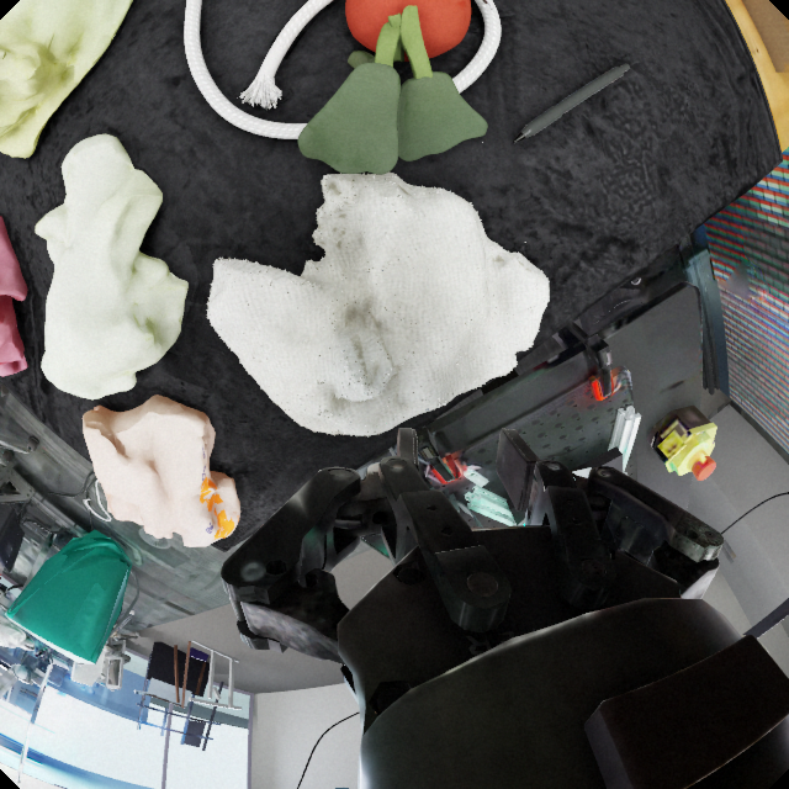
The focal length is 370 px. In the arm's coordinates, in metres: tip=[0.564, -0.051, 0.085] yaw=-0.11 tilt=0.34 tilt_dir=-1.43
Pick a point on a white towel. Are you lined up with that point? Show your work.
White towel: pixel (430, 259)
Going straight down, the gripper lands at: (420, 345)
Offset right in the image ~ 0.005 m
Offset up in the image ~ 0.060 m
Image right, in the arm's axes = (cos(yaw), sin(yaw)) = (cos(-0.11), sin(-0.11)) = (0.994, -0.110)
Image up, in the arm's axes = (-sin(yaw), cos(yaw)) = (0.110, 0.994)
Move = offset right * image right + offset up * image up = 0.005 * (0.994, -0.110) + 0.060 * (0.110, 0.994) = (0.012, 0.059) m
New position = tip + move = (0.564, -0.051) + (0.012, 0.059) = (0.576, 0.008) m
Distance to move = sqrt(0.012**2 + 0.059**2) = 0.060 m
Lined up (within 0.02 m)? 0.060 >= 0.02, so no
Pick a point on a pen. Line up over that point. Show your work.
Pen: pixel (598, 81)
Going straight down, the gripper lands at: (420, 345)
Offset right in the image ~ 0.143 m
Offset up in the image ~ 0.223 m
Image right, in the arm's axes = (cos(yaw), sin(yaw)) = (cos(-0.11), sin(-0.11)) = (0.994, -0.110)
Image up, in the arm's axes = (-sin(yaw), cos(yaw)) = (0.110, 0.994)
Move = offset right * image right + offset up * image up = 0.143 * (0.994, -0.110) + 0.223 * (0.110, 0.994) = (0.167, 0.206) m
New position = tip + move = (0.564, -0.051) + (0.167, 0.206) = (0.731, 0.155) m
Distance to move = sqrt(0.167**2 + 0.206**2) = 0.265 m
Lined up before the move (within 0.02 m)? 0.265 >= 0.02, so no
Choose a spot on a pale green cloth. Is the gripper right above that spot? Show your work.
Pale green cloth: pixel (88, 349)
Going straight down, the gripper lands at: (420, 345)
Offset right in the image ~ -0.249 m
Offset up in the image ~ 0.018 m
Image right, in the arm's axes = (cos(yaw), sin(yaw)) = (cos(-0.11), sin(-0.11)) = (0.994, -0.110)
Image up, in the arm's axes = (-sin(yaw), cos(yaw)) = (0.110, 0.994)
Move = offset right * image right + offset up * image up = -0.249 * (0.994, -0.110) + 0.018 * (0.110, 0.994) = (-0.246, 0.045) m
New position = tip + move = (0.564, -0.051) + (-0.246, 0.045) = (0.318, -0.006) m
Distance to move = sqrt((-0.246)**2 + 0.045**2) = 0.250 m
Lined up (within 0.02 m)? 0.250 >= 0.02, so no
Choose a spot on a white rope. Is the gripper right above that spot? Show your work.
White rope: pixel (202, 83)
Going straight down, the gripper lands at: (420, 345)
Offset right in the image ~ -0.160 m
Offset up in the image ~ 0.199 m
Image right, in the arm's axes = (cos(yaw), sin(yaw)) = (cos(-0.11), sin(-0.11)) = (0.994, -0.110)
Image up, in the arm's axes = (-sin(yaw), cos(yaw)) = (0.110, 0.994)
Move = offset right * image right + offset up * image up = -0.160 * (0.994, -0.110) + 0.199 * (0.110, 0.994) = (-0.137, 0.215) m
New position = tip + move = (0.564, -0.051) + (-0.137, 0.215) = (0.427, 0.164) m
Distance to move = sqrt((-0.137)**2 + 0.215**2) = 0.255 m
Lined up (within 0.02 m)? 0.255 >= 0.02, so no
